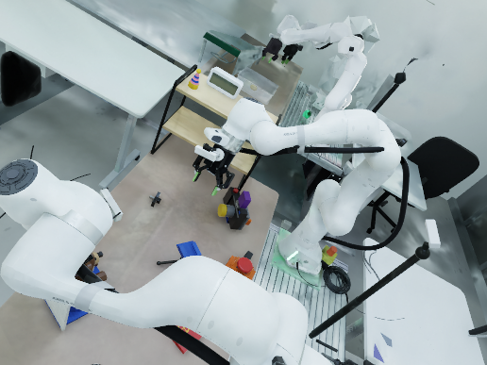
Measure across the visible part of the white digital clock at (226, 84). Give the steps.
Physical size: about 13.4 cm
Edges: (209, 73), (239, 92)
Apparent size = sqrt((239 - 209)^2 + (92 - 73)^2) = 36 px
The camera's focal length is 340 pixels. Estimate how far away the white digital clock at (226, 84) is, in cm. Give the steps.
Distance from the camera = focal length * physical size / apparent size = 340 * 13.4 / 36 = 126.6 cm
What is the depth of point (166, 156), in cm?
148.5
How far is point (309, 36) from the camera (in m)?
2.082
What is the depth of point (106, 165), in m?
2.436
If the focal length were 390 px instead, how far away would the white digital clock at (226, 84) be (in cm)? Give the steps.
Distance from the camera = focal length * physical size / apparent size = 390 * 13.4 / 36 = 145.2 cm
